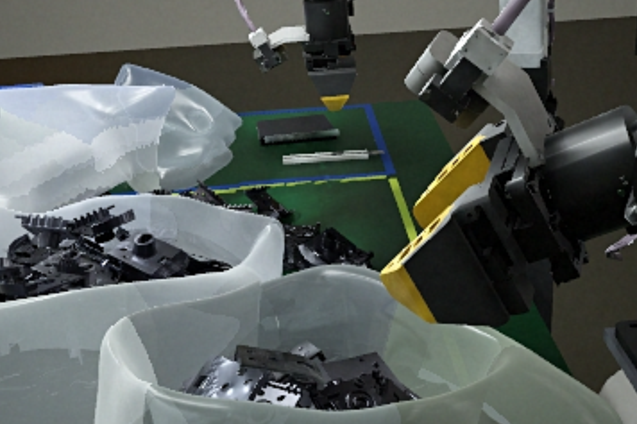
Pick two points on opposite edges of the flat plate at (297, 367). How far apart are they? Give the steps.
Real size ≈ 5.5 cm
Edge pixels: (234, 358), (322, 374)
Apparent size = sqrt((322 - 234)^2 + (374 - 358)^2) = 89 px
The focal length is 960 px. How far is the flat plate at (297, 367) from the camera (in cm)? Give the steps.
Depth = focal length * real size / apparent size = 960 * 5.5 / 89 = 59.3 cm
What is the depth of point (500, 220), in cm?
45.2
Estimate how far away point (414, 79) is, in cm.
49.1
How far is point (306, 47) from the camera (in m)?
1.205
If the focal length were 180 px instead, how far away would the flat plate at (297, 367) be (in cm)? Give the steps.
Depth = focal length * real size / apparent size = 180 * 5.5 / 89 = 11.1 cm
